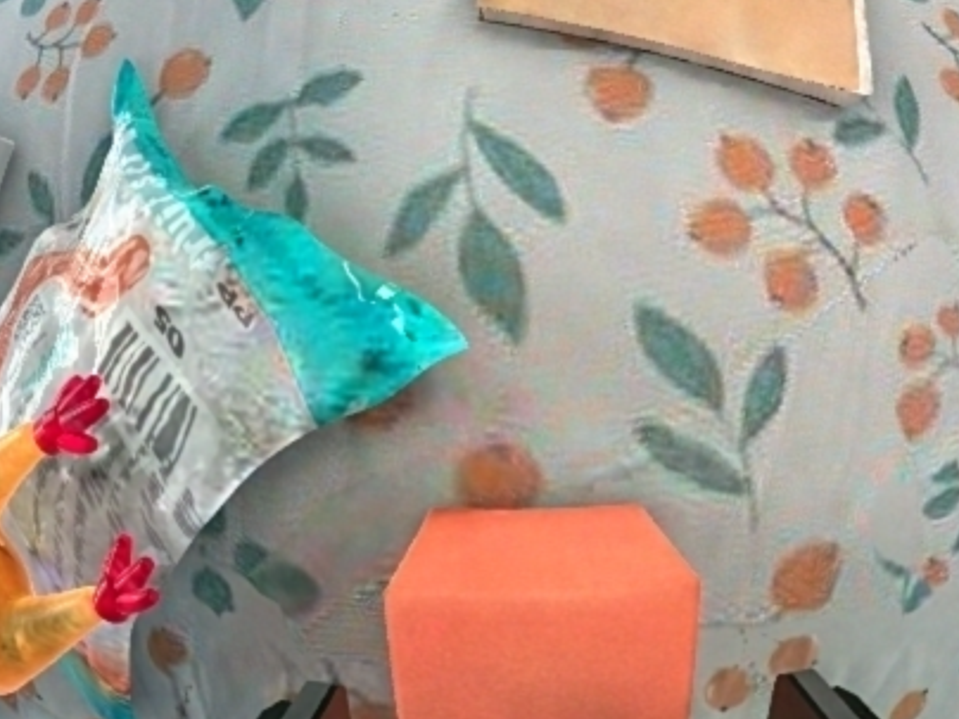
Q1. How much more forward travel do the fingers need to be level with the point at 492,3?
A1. 3.0 in

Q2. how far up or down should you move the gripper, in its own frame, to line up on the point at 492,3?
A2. 7.6 in up

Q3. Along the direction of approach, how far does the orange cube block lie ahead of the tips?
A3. 0.6 in

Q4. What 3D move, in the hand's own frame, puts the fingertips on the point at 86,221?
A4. 6.5 in to the left, then 4.6 in up, then 2.4 in forward

